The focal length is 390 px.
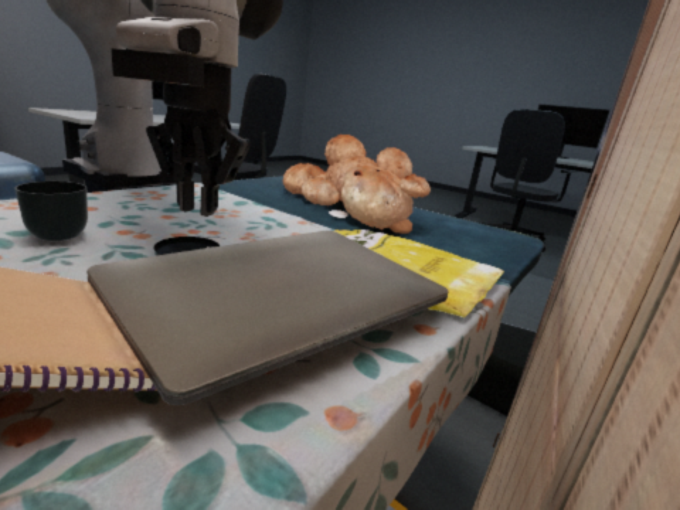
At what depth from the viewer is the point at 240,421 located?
0.260m

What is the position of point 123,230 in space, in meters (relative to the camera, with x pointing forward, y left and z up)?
(0.573, 0.327, 0.037)

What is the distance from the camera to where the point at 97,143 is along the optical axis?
0.796m

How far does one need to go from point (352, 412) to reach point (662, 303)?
238 mm

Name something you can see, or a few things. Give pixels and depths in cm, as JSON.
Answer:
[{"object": "black cup", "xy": [55, 214], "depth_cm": 47.2}, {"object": "grey laptop", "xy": [343, 285], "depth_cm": 39.3}, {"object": "brown teddy bear", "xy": [381, 196], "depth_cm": 73.0}]

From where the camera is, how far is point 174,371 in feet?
0.793

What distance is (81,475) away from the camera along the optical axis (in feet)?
0.680

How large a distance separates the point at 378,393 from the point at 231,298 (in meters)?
0.145

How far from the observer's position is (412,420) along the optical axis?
0.337 m

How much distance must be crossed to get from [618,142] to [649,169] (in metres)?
0.280

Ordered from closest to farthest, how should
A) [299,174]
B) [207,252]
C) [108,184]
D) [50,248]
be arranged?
[207,252] < [50,248] < [108,184] < [299,174]

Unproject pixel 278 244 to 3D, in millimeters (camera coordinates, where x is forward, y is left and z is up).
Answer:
(469, 76, 13)

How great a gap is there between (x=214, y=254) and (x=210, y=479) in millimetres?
243

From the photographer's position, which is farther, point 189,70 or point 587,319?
point 587,319

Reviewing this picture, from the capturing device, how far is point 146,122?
831 mm

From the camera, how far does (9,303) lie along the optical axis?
264mm

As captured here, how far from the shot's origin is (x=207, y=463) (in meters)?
0.226

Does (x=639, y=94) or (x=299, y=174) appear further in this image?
(x=299, y=174)
